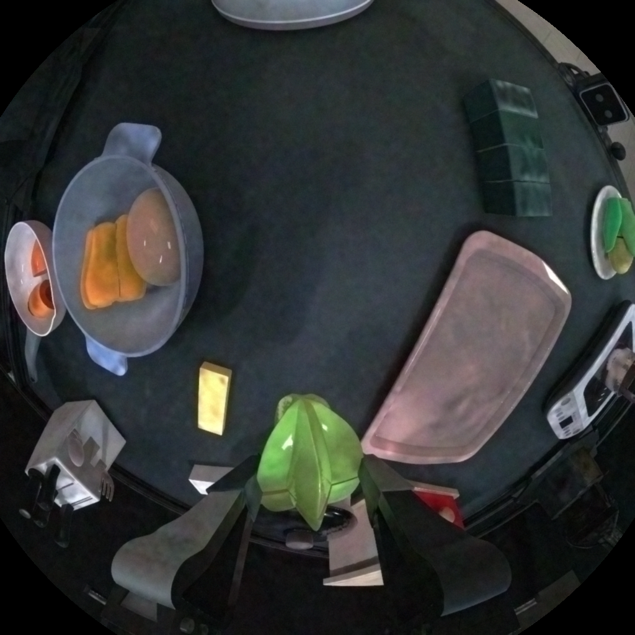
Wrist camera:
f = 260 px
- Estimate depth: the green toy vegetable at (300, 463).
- about 82 millimetres
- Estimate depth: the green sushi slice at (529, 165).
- about 98 millimetres
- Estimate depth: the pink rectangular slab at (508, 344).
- about 183 millimetres
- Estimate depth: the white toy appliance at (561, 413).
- about 195 millimetres
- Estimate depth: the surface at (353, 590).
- about 315 millimetres
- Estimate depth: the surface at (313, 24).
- about 89 millimetres
